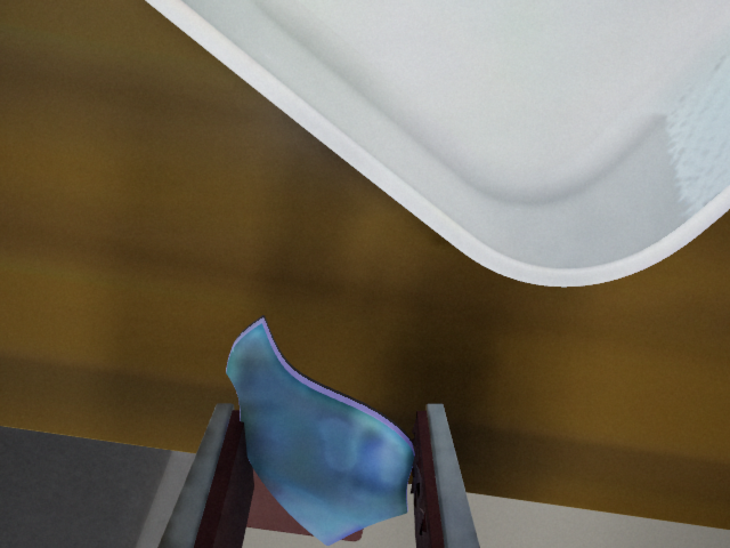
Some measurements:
**Tell me how far into the scene the point at x=484, y=354 sits, measured from the camera.
[1] 30cm
[2] 16cm**
1

**How much distance separates the camera from the point at x=202, y=72?
[1] 54cm
[2] 25cm**
2

**Check which of the point at x=556, y=235 and the point at x=270, y=88 is farther from the camera.
[1] the point at x=556, y=235
[2] the point at x=270, y=88**
1

**Where along the depth axis is the point at x=220, y=317, counting from the camera?
[1] 46cm
[2] 30cm**
2

**Is the point at x=630, y=376 more than 70cm from where the picture was taken?
[1] No
[2] Yes**
1

**Is the point at x=578, y=469 nearer than 80cm to the camera or not?
[1] No
[2] Yes**
2

**How much is the distance from the point at x=220, y=317 to the point at x=202, y=72?
[1] 10cm
[2] 18cm
[3] 6cm**
1

